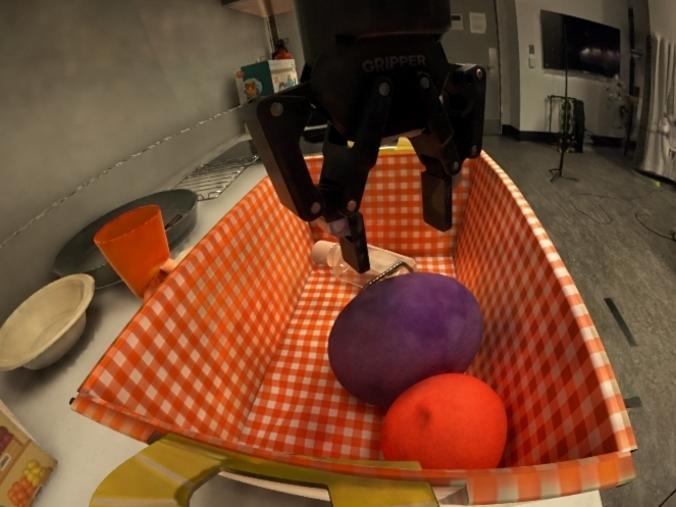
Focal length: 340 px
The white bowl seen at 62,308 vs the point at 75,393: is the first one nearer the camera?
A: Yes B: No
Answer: B
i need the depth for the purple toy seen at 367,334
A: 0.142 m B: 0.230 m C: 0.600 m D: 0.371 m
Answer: A
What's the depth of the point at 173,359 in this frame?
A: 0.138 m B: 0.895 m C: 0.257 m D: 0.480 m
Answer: A
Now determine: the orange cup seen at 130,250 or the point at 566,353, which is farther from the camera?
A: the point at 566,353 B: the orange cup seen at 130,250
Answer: B
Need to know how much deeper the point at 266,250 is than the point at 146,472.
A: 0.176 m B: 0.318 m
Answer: A
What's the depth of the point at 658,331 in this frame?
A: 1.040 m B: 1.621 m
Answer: A
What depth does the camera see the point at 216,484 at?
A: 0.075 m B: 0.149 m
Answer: B
